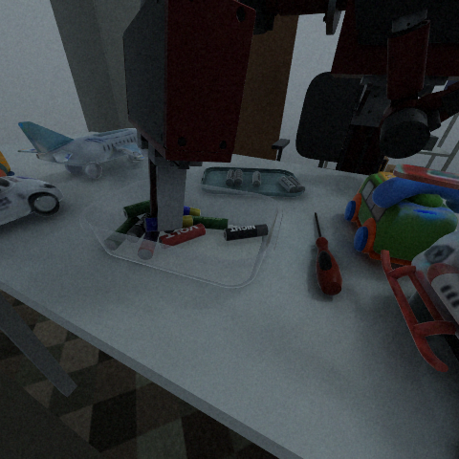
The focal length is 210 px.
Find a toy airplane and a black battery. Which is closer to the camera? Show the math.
Toy airplane: at (104, 142), depth ≈ 38.1 cm
Black battery: at (263, 231), depth ≈ 23.8 cm
Depths: 23.8 < 38.1
Closer: black battery
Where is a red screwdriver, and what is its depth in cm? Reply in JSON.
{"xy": [327, 268], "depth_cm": 18.3}
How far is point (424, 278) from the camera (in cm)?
14.3
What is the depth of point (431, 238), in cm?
18.6
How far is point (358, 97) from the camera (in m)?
0.684
